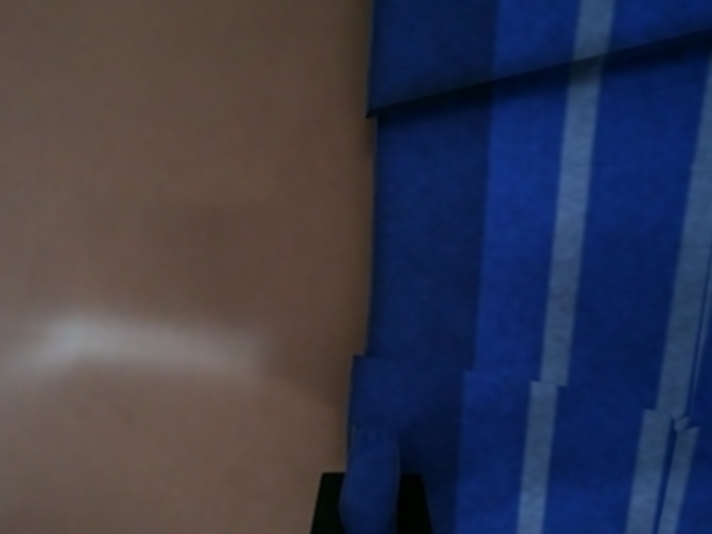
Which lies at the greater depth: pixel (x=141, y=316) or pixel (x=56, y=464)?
pixel (x=56, y=464)
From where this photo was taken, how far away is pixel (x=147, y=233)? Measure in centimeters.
approximately 11.2 centimeters
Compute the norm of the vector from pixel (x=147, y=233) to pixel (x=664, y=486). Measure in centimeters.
approximately 15.7 centimeters
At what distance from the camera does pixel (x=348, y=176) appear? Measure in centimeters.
approximately 9.4 centimeters
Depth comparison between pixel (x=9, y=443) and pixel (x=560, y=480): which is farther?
pixel (x=9, y=443)
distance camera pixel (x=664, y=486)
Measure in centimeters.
approximately 8.2 centimeters
